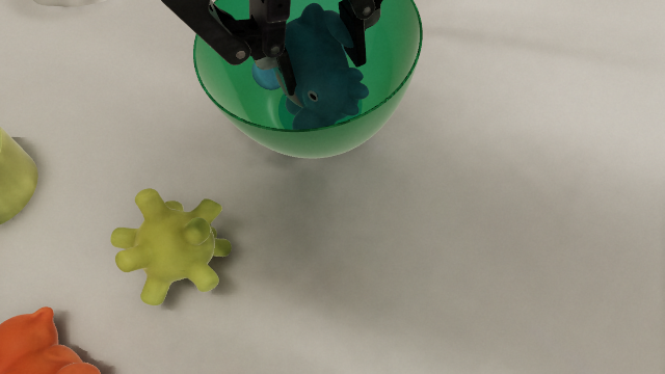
the yellow spiky toy at <185, 238> depth estimate	26.6 cm.
larger camera distance the spot at <251, 21> or the spot at <451, 169>	The spot at <451, 169>.
the spot at <661, 290> observed depth	28.0 cm.
the spot at <242, 178> camera distance	34.5 cm.
